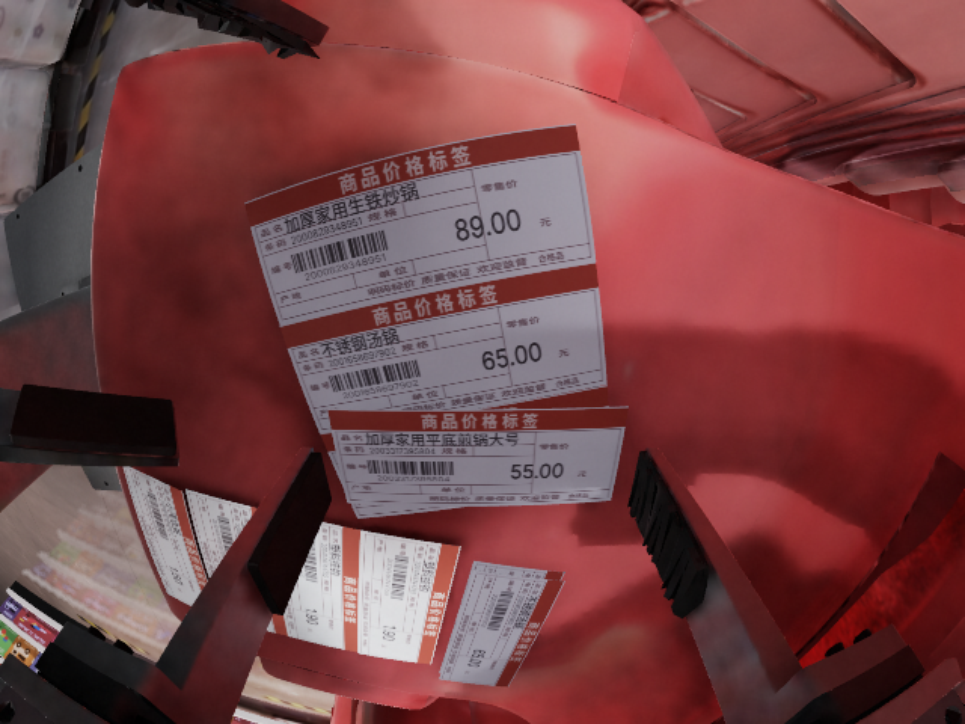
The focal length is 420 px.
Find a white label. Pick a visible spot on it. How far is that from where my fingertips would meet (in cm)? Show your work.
Where the fingertips would meet: pixel (479, 481), depth ≈ 12.2 cm
White label: pixel (438, 460), depth ≈ 13.2 cm
Ahead = object depth - fingertip depth = 13.2 - 12.2 = 1.0 cm
Right of the fingertips ≈ -1.3 cm
Down from the fingertips ≈ -0.4 cm
Distance = √(ahead² + right² + down²) = √(1.0² + (-1.3)² + (-0.4)²) = 1.7 cm
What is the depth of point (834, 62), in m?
0.110
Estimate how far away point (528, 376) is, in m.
0.124
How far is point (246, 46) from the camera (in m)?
0.085
